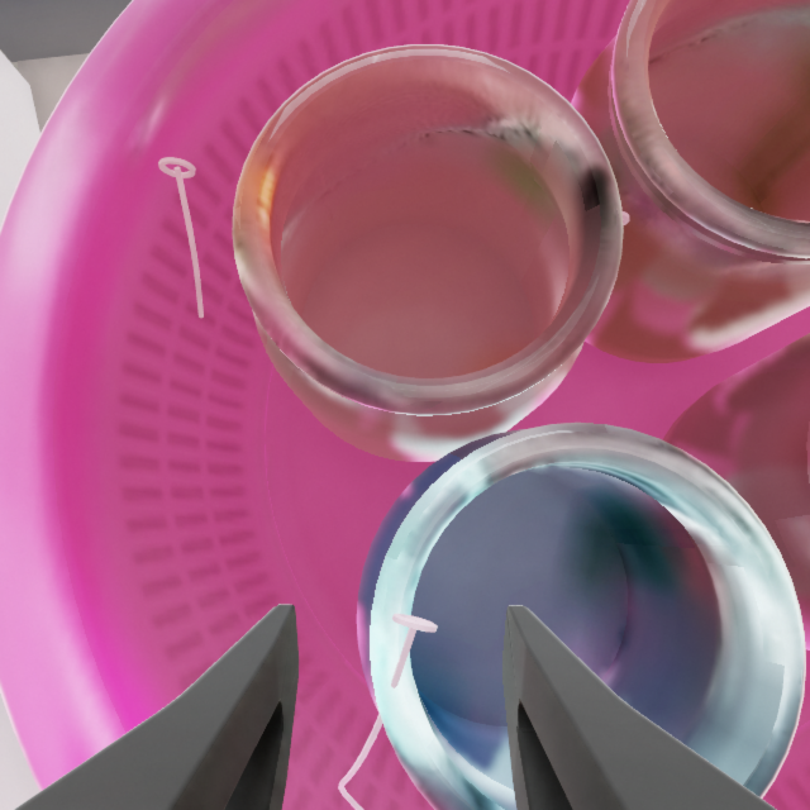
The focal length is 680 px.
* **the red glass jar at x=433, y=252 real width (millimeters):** 76
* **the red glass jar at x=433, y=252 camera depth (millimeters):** 224
